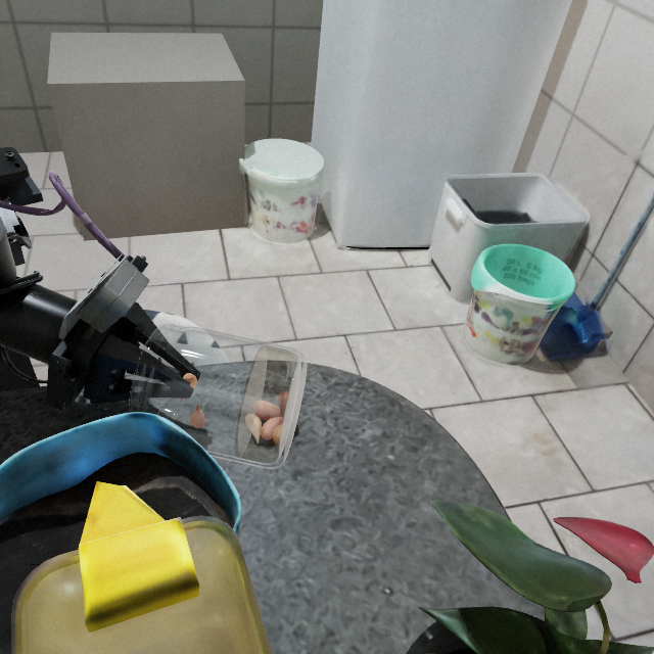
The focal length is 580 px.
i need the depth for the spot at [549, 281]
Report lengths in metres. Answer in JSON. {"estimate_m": 1.73}
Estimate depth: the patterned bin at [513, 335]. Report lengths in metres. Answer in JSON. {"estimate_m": 1.65}
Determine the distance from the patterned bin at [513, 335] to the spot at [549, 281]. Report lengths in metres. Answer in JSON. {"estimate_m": 0.22}
